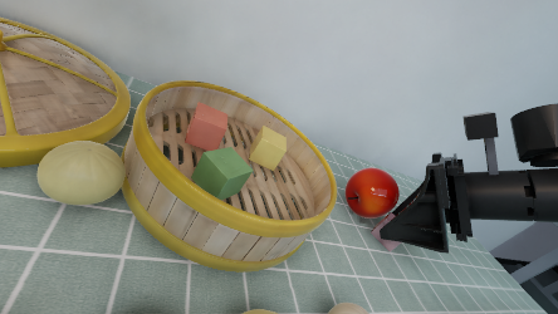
To grasp the red apple near (367, 196), the gripper must open about seven centimetres.
The camera's distance to the green cube near (226, 166) comes out to twenty-two centimetres.
The depth of the red apple near (367, 196) is thirty-five centimetres.
